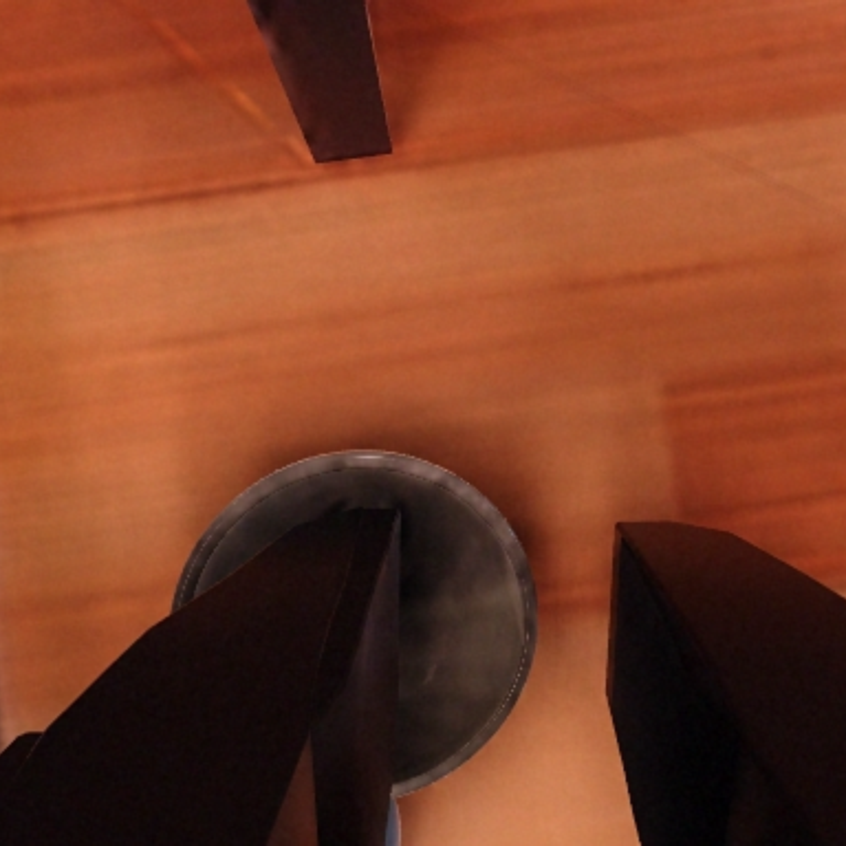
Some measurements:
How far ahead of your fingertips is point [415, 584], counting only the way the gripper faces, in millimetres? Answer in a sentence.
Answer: Along the tool axis, point [415, 584] sits beyond the tool tip by 11 millimetres.
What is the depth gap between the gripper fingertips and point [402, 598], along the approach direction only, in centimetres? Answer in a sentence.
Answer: The gripper's remaining advance to be level with point [402, 598] is 1.1 centimetres.
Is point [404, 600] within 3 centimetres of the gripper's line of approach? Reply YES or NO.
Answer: YES
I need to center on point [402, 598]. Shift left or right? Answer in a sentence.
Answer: Measured against the claw, point [402, 598] lies left.
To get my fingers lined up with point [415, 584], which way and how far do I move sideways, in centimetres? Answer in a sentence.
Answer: The left/right displacement of point [415, 584] relative to the tool tip is 1.1 centimetres left.
